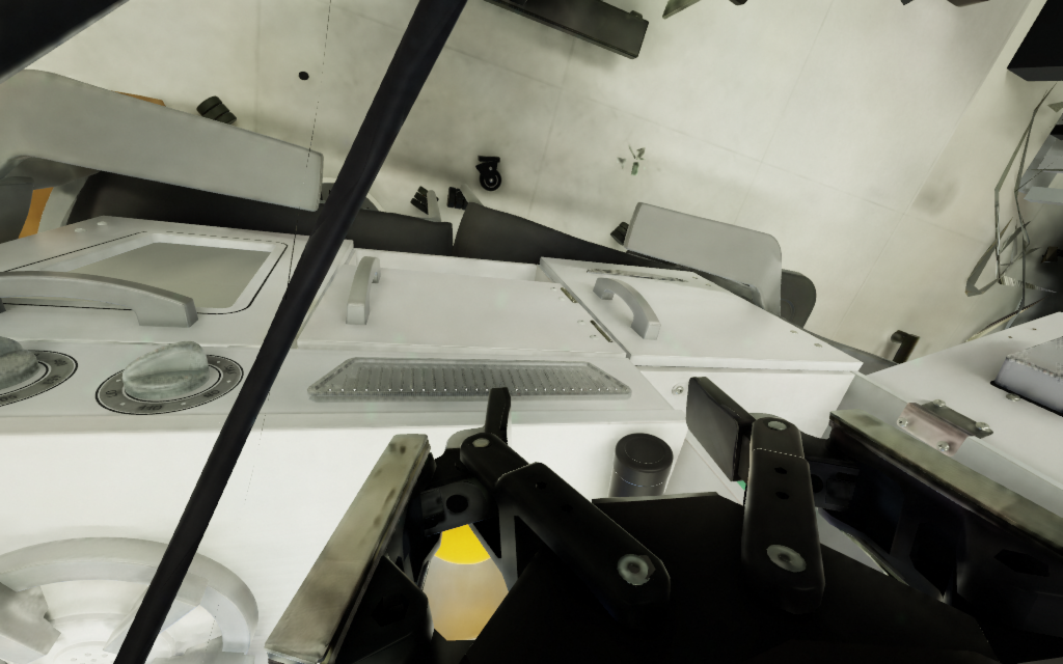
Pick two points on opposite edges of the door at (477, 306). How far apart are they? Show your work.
Real size: about 23.6 cm
Edges: (319, 302), (584, 309)
Size in pixels = sqrt((584 - 319)^2 + (309 - 302)^2) = 265 px
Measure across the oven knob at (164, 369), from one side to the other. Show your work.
Real size: about 2.6 cm
Edges: (157, 348), (173, 396)
Size in pixels = sqrt((173 - 157)^2 + (396 - 348)^2) = 51 px
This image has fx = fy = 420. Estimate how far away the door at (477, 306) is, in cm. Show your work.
Depth = focal length * real size / size in pixels = 420 * 23.6 / 265 = 37.4 cm
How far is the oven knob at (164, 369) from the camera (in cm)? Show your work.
Depth = focal length * real size / size in pixels = 420 * 2.6 / 51 = 21.4 cm
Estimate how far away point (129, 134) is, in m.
0.320
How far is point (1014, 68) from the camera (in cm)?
120.0
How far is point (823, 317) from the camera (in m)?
1.458
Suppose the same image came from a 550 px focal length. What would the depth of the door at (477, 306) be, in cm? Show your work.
Depth = focal length * real size / size in pixels = 550 * 23.6 / 265 = 49.0 cm
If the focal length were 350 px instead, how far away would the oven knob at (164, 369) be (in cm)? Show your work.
Depth = focal length * real size / size in pixels = 350 * 2.6 / 51 = 17.8 cm
